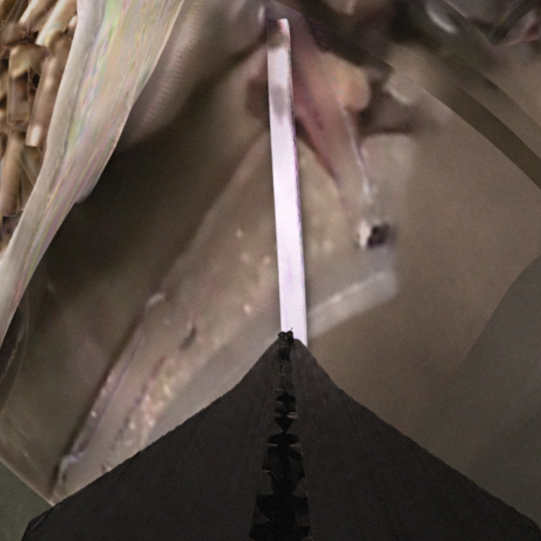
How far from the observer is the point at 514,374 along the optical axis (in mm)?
151

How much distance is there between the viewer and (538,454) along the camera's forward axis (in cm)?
14.6

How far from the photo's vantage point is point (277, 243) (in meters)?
0.19

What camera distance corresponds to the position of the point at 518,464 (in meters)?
0.15

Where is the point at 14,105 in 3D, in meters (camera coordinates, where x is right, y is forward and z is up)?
(-0.092, 0.101, 0.058)

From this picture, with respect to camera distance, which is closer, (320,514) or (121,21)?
(320,514)

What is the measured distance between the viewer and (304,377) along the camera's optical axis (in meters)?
0.06

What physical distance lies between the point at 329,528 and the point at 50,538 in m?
0.02

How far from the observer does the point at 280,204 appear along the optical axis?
18.7cm

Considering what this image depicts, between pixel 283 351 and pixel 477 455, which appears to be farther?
pixel 477 455

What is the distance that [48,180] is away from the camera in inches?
3.19

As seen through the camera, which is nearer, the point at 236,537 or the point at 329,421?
the point at 236,537

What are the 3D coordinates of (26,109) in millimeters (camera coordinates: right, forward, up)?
(-89, 105, 58)

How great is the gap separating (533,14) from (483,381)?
0.20 metres

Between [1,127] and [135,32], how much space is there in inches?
2.37

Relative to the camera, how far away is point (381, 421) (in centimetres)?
4.3

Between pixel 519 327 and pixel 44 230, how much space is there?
0.710ft
